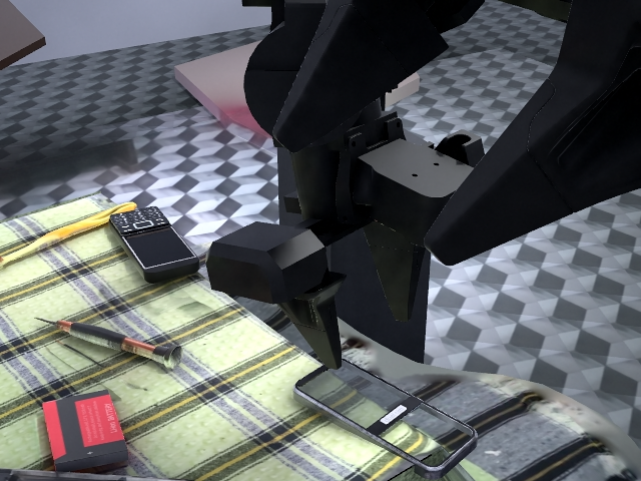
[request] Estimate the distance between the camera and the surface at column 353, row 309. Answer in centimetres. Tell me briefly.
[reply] Maybe 103.4 cm.
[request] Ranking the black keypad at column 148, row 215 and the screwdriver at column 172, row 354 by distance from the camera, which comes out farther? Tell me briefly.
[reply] The black keypad is further.
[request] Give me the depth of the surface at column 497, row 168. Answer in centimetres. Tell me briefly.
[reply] The surface at column 497, row 168 sits about 21.1 cm away.
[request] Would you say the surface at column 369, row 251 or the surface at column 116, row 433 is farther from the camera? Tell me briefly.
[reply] It's the surface at column 369, row 251.
